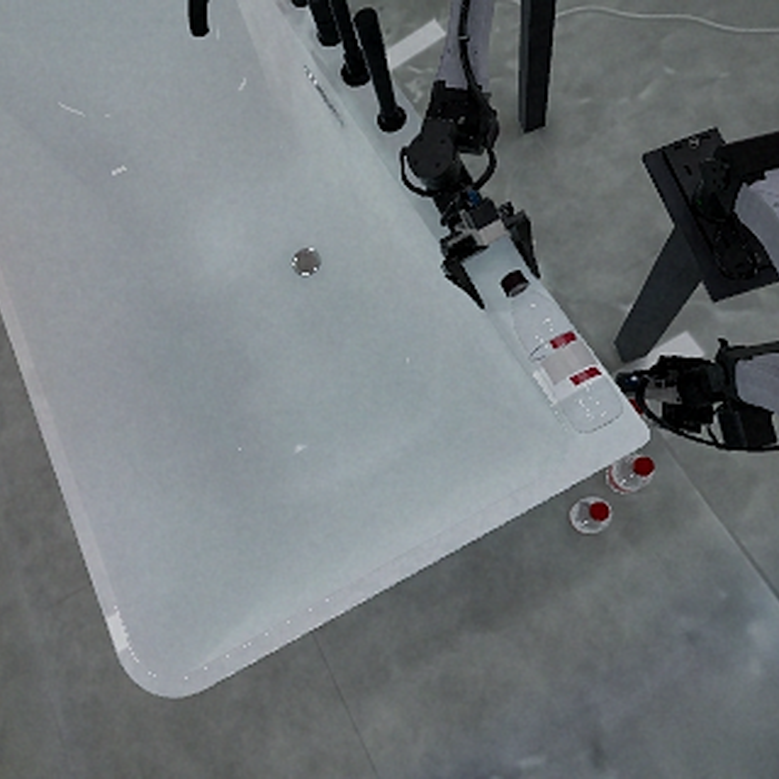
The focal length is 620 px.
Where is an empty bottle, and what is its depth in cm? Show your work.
Location: (570, 368)
Edge pixels: (510, 273), (603, 425)
Span in pixels = √((603 - 510)² + (425 - 273)²) = 178 px
Physical span ≈ 22.2 cm
Distance from the camera = focal length · physical span / span in pixels = 620 · 22.2 / 178 = 77.3 cm
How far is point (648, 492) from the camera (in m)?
1.25
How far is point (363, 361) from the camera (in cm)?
136.9
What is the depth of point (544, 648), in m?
1.23
